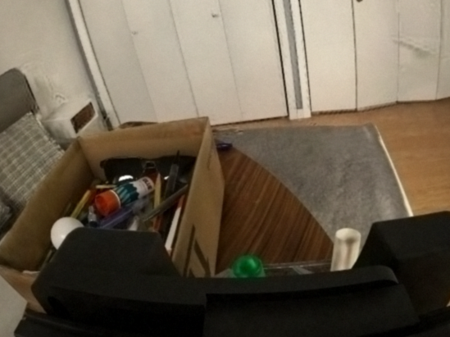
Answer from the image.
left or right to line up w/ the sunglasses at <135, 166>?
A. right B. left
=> B
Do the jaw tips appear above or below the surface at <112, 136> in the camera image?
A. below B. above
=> A
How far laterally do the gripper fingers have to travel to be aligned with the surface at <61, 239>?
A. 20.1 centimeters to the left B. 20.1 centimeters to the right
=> A
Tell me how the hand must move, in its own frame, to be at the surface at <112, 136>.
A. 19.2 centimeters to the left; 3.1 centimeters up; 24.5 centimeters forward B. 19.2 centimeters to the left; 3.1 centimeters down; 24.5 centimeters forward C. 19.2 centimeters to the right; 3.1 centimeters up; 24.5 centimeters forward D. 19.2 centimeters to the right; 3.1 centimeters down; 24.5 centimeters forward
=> B
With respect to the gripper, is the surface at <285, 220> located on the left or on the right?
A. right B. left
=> A
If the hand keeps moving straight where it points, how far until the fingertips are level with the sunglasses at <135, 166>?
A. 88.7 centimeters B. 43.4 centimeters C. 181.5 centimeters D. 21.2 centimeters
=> D
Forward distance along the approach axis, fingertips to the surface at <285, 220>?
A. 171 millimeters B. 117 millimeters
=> A
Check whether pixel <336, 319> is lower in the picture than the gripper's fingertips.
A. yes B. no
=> A
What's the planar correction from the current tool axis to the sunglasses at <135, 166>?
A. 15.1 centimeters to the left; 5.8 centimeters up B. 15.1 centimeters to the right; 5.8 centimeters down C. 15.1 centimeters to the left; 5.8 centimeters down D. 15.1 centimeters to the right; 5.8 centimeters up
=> C
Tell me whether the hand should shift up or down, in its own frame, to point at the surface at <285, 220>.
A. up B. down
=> B
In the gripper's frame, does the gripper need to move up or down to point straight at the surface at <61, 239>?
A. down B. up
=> A
